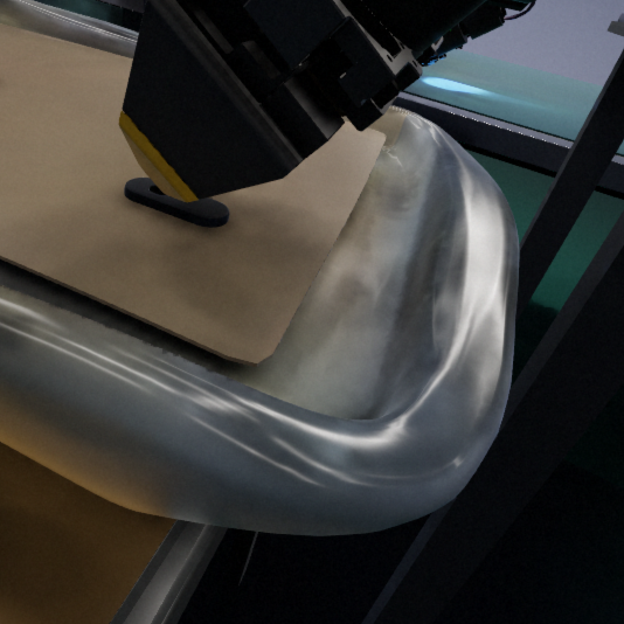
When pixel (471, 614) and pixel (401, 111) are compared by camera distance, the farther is pixel (471, 614).
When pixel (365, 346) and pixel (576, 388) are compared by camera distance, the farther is pixel (576, 388).
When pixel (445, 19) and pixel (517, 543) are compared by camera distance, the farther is pixel (517, 543).
